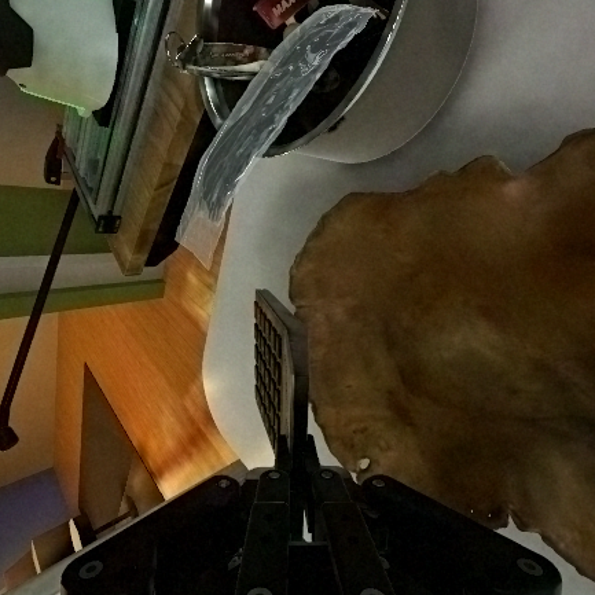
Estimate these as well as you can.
(1) Which of the surface at [327, 254] or the clear plastic strip @ [340, 28] is the shorter distance from the camera?
Solution: The clear plastic strip @ [340, 28].
(2) In three-dimensional space, how far apart are the surface at [548, 109] and the clear plastic strip @ [340, 28]? Use inches.
Solution: 5.2 in.
(3) How far off is the surface at [373, 246] from whoever took this picture? Use inches.
Solution: 10.7 in.
(4) What is the Euclidean distance between the surface at [327, 254] and the surface at [373, 246]? Use inches.
Solution: 1.5 in.
(5) Pick the nearer of the surface at [586, 179] and the surface at [513, 289].
Solution: The surface at [586, 179].
(6) From this vantage point, how far off is the surface at [548, 109]? Use inches.
Solution: 8.5 in.
(7) Depth of the surface at [480, 437] from the viewer? Use inches.
Solution: 9.3 in.
